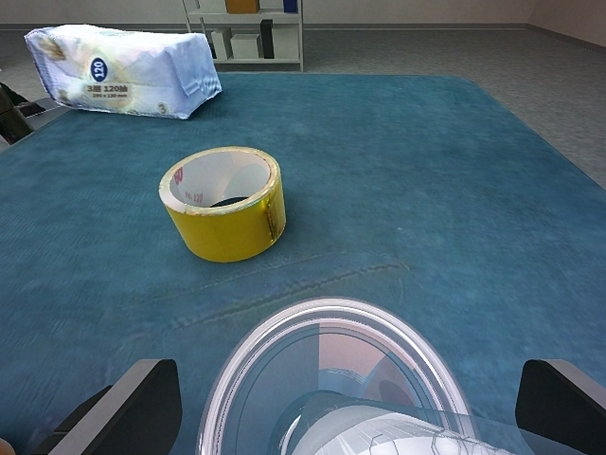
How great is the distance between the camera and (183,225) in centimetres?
19.1

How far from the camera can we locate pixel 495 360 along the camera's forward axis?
0.153m

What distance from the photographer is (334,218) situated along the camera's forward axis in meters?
0.246

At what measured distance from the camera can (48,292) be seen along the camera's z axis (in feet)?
0.667

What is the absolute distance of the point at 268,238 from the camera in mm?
215

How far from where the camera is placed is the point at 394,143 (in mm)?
340

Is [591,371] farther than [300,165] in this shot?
No

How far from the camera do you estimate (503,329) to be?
0.166m

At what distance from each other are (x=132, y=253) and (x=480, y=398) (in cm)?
26.7

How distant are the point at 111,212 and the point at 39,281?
7.8 cm

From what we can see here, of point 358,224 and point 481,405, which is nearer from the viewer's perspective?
point 481,405

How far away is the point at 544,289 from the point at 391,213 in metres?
0.128

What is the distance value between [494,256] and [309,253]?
0.154 m

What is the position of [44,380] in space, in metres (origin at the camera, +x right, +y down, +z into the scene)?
(-0.151, 0.089, 0.161)

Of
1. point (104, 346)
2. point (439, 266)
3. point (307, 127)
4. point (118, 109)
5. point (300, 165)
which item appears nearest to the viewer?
point (104, 346)

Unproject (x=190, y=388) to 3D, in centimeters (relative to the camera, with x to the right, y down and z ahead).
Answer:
(-6.3, 9.2, 15.3)

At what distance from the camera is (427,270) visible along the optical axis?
0.200m
